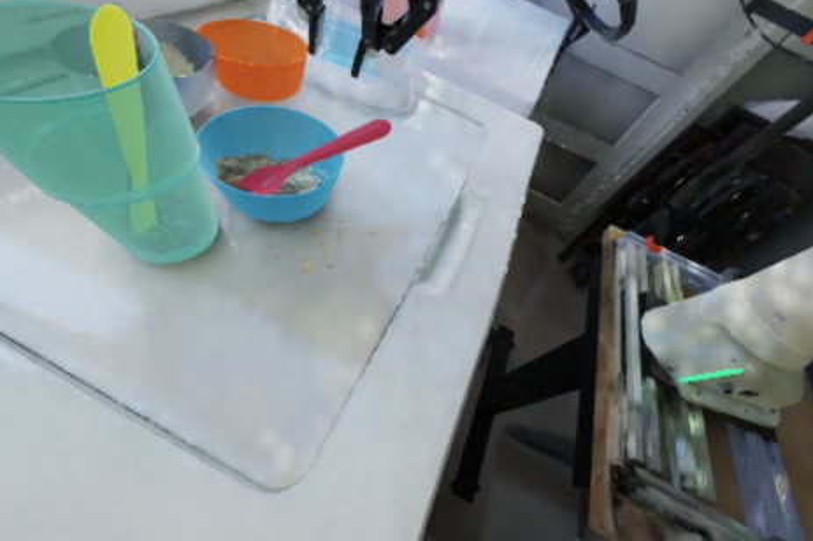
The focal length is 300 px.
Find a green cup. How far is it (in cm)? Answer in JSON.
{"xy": [122, 162], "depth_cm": 15.1}
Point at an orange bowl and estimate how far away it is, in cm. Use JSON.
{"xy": [243, 44], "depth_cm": 39.1}
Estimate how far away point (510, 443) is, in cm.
109.3
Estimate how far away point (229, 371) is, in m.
0.209
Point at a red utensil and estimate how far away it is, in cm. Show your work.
Position in the image: (355, 137)
Opposite edges: (247, 189), (387, 119)
Size in the image = √((387 - 247)² + (189 - 119)²) = 157 px
Real size ≈ 14.5 cm
Distance = focal length × real size / size in the image = 300 × 14.5 / 157 = 27.7 cm
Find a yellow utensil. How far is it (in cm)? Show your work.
Position in the image: (118, 57)
Opposite edges: (93, 49), (133, 39)
Size in the image = √((133 - 93)² + (49 - 39)²) = 41 px
Real size ≈ 1.7 cm
Distance = focal length × real size / size in the image = 300 × 1.7 / 41 = 12.4 cm
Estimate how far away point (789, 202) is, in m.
1.076
